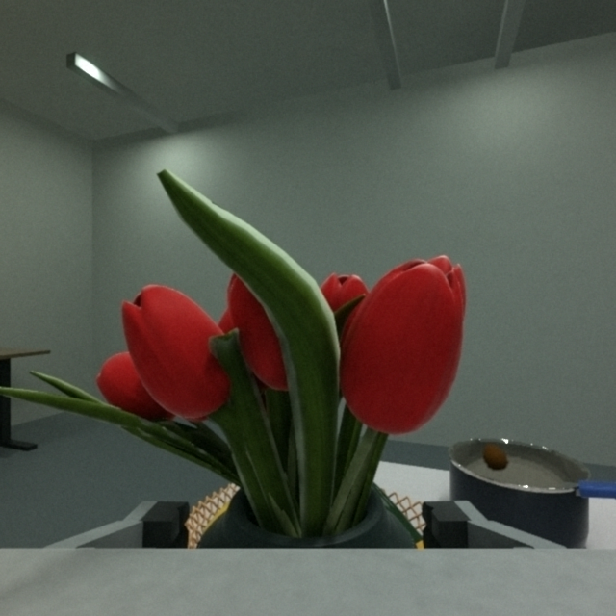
How far are the gripper fingertips from the spot at pixel (232, 447) (centimeters)?

Around 3.7 centimetres to the spot at pixel (232, 447).

My fingers vs the spot at pixel (252, 440): how far apart, left to right (centimeters)?

Estimate: 1.9 centimetres to the left.

Measure the sideways offset of the spot at pixel (184, 429) from the jaws. In centimeters, please.

5.8 centimetres to the left.

By how much should the gripper move forward to bring its tips level with the spot at pixel (184, 429) (centimeters)?

5.1 centimetres forward.

wrist camera vertical offset from the gripper axis to the spot at pixel (252, 440)
In centimeters, please.

You need 2.5 centimetres up.

To point my fingers straight at the spot at pixel (184, 429), up or down in my image?

Camera frame says up.

Along the gripper's axis, how far is the spot at pixel (252, 440) ahead of the jaws (centimeters)?

The spot at pixel (252, 440) is 0.7 centimetres ahead.

